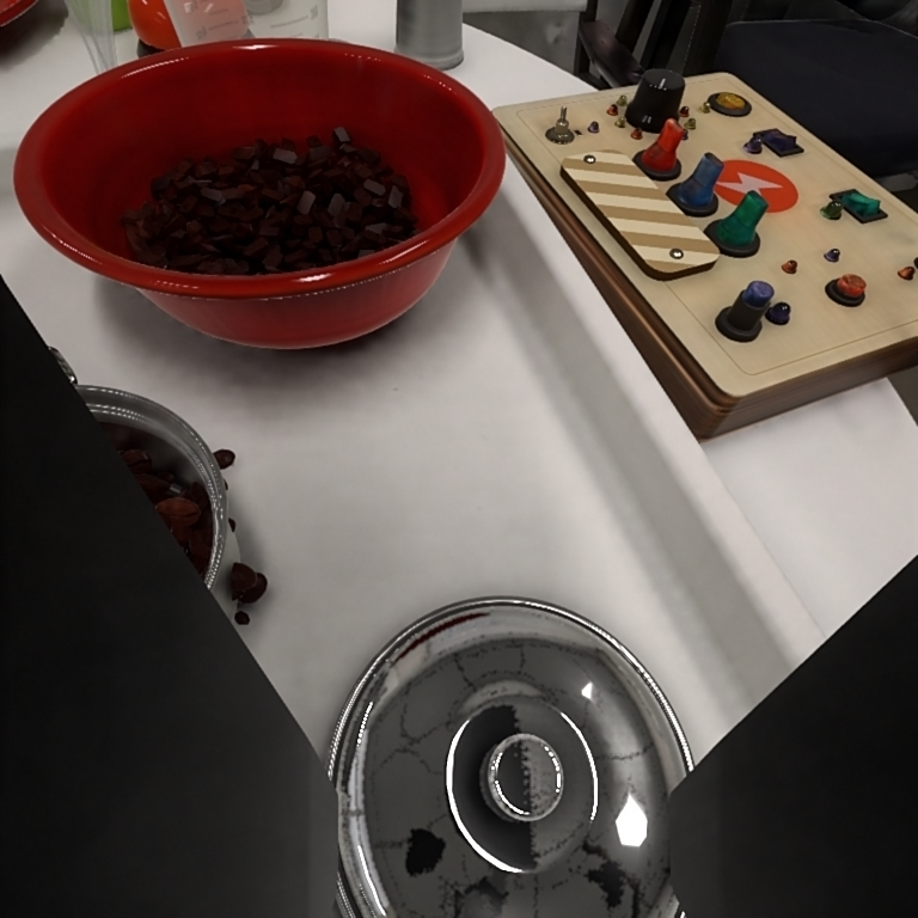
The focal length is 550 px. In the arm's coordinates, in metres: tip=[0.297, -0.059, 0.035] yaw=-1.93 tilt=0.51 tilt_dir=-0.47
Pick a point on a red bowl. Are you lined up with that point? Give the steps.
Red bowl: at (282, 175)
Going straight down, the gripper lands at: (467, 822)
Gap right in the picture ~ -0.083 m
Gap up in the picture ~ 0.254 m
Picture right, in the arm's axes = (cos(yaw), sin(yaw)) = (cos(-1.93), sin(-1.93)) = (-0.352, -0.936)
Picture up, in the arm's axes = (-sin(yaw), cos(yaw)) = (0.936, -0.352)
Move = gap right * picture right + gap up * picture up = -0.083 * (-0.352, -0.936) + 0.254 * (0.936, -0.352) = (0.267, -0.012) m
Goal = tip + move = (0.297, -0.059) + (0.267, -0.012) = (0.564, -0.071) m
Length of the move = sqrt(0.267**2 + (-0.012)**2) = 0.267 m
Lined up (within 0.02 m)? 0.267 >= 0.02, so no
